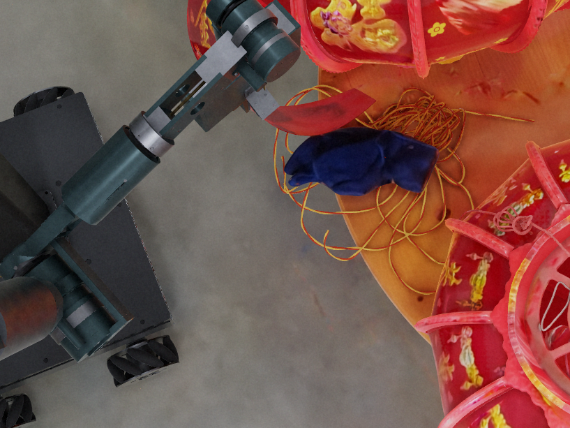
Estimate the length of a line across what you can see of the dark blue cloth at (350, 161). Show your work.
Real size ≈ 23.8 cm
Opposite edges: (287, 161), (436, 161)
Apparent size = 436 - 287 = 149 px
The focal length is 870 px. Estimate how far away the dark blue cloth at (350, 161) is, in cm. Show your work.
Distance from the camera = focal length × real size / apparent size = 870 × 23.8 / 149 = 139.0 cm
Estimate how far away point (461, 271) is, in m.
1.178
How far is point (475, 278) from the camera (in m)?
1.159
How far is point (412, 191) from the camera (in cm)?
139.5
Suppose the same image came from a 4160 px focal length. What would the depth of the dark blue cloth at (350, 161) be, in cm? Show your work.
Distance from the camera = focal length × real size / apparent size = 4160 × 23.8 / 149 = 664.5 cm
